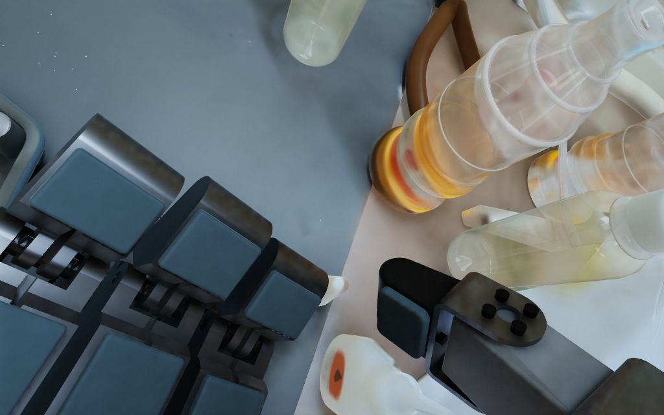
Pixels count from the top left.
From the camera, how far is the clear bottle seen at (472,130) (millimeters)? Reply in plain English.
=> 131 mm, roughly.
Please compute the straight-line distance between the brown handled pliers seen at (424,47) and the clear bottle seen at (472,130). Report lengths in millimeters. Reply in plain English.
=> Roughly 111 mm.
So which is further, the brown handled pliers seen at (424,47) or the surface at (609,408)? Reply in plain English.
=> I'd go with the brown handled pliers seen at (424,47).
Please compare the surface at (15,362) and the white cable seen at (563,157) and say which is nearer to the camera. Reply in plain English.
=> The surface at (15,362) is closer to the camera.
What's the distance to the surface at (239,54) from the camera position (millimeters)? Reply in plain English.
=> Roughly 192 mm from the viewpoint.
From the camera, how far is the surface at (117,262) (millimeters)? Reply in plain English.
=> Estimated at 110 mm.
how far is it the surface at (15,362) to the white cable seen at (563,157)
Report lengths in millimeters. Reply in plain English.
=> Roughly 227 mm.
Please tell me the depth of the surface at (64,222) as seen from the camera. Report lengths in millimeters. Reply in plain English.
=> I'd estimate 80 mm.
